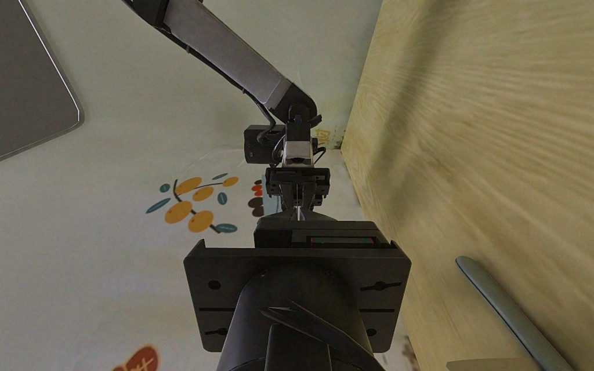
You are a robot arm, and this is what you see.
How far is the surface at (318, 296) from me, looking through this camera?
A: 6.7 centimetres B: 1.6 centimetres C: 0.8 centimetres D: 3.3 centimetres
A
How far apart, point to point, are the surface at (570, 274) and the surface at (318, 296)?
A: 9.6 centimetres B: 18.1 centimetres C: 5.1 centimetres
B
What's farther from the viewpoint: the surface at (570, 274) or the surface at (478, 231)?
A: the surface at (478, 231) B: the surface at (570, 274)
A
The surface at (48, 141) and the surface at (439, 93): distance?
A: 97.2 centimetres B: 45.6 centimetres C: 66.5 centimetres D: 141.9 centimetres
A
